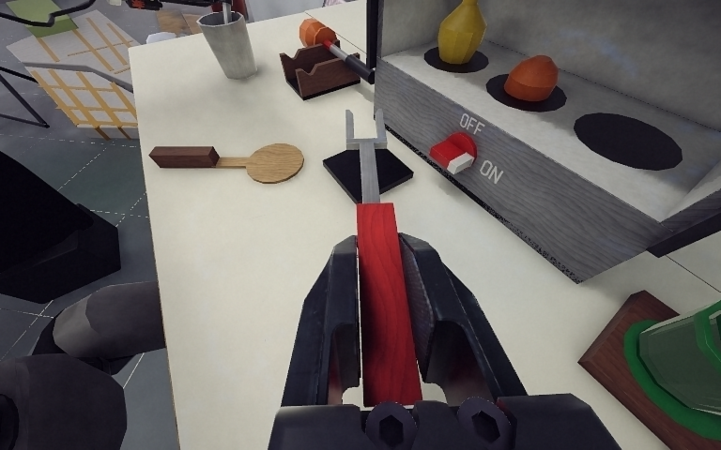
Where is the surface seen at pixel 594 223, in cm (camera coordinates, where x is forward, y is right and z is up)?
(17.0, 16.6, 0.1)

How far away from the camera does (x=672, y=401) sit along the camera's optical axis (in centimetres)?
14.9

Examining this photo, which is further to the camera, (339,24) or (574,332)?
(339,24)

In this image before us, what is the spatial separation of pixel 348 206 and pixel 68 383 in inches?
12.00

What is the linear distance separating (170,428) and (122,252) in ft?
2.567

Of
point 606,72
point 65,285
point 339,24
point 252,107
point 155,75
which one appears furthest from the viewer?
point 65,285

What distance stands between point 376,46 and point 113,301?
0.443 metres

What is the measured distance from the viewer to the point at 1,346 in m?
0.872

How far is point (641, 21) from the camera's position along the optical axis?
19.5 centimetres

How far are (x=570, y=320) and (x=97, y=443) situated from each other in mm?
419

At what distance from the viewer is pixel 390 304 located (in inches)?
3.10

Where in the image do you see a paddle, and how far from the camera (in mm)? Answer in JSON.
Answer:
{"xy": [263, 160], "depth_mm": 291}

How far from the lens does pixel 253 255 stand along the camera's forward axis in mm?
224

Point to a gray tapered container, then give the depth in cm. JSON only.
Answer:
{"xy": [232, 37], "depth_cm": 36.6}

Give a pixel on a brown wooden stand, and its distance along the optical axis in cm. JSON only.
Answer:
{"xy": [615, 355], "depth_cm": 16.3}

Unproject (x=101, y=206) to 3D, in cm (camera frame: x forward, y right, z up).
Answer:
(123.6, -133.1, 9.4)

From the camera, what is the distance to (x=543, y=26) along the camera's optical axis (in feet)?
0.810

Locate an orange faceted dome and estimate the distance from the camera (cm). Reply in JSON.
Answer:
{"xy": [519, 82], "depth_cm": 21.2}

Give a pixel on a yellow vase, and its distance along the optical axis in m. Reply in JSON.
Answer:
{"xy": [461, 37], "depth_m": 0.237}

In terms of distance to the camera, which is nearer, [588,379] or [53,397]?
[588,379]

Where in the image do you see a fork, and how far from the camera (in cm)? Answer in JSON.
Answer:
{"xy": [382, 309], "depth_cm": 7.8}

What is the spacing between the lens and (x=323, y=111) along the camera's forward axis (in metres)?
0.358

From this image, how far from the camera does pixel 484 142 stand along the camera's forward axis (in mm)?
212
